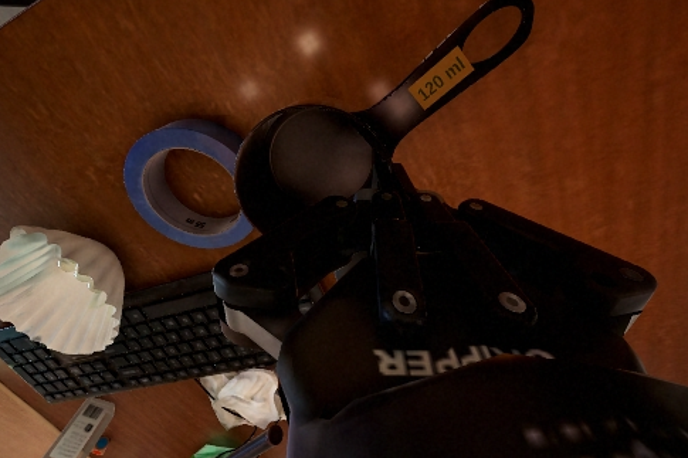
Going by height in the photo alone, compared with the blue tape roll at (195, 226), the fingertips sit higher.
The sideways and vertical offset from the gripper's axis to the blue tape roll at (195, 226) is 15.2 centimeters left and 8.3 centimeters down.
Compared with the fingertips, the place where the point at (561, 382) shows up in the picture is lower.
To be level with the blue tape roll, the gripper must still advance 7.8 centimeters.
